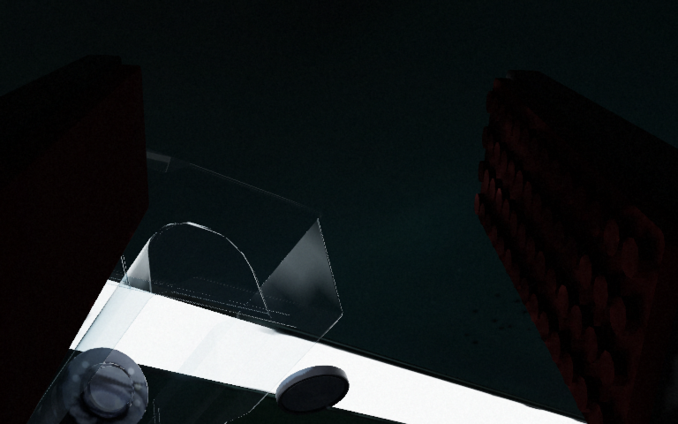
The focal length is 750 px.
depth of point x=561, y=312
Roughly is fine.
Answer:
0.07 metres
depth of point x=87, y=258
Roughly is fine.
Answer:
0.08 metres
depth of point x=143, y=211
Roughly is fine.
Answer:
0.11 metres
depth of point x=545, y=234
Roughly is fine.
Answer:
0.08 metres
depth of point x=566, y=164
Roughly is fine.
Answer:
0.07 metres
